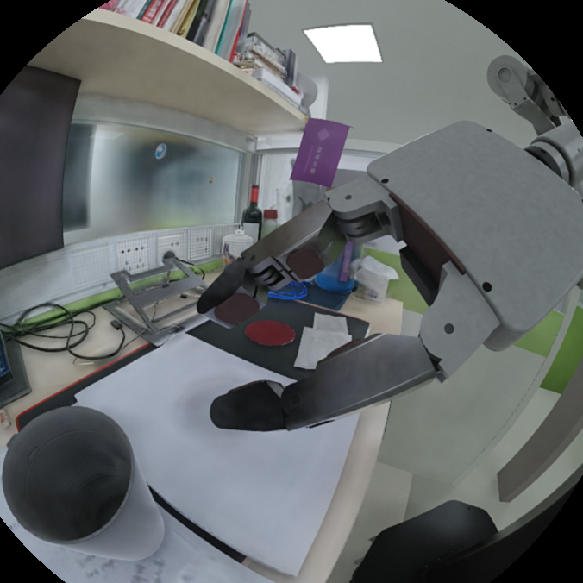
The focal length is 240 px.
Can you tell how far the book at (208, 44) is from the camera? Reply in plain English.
It's about 256 millimetres away.
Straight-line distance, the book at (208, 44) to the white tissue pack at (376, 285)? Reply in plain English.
About 676 millimetres.
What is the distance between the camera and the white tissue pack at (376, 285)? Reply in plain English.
Its depth is about 608 millimetres.
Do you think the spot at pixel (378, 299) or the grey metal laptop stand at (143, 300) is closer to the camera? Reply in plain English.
The grey metal laptop stand at (143, 300) is nearer the lens.
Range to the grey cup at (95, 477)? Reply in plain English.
The camera is 92 millimetres from the grey cup at (95, 477).
